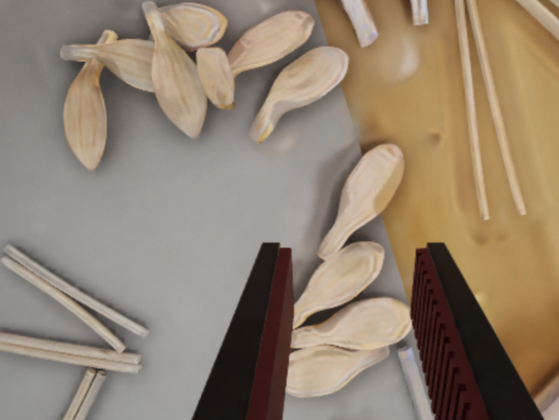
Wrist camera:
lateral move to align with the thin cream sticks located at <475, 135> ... right: 7.2 centimetres
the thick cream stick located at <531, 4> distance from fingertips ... 21.3 centimetres
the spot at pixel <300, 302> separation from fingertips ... 12.8 centimetres
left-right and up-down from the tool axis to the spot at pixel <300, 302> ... left: 2.2 centimetres / down: 7.7 centimetres
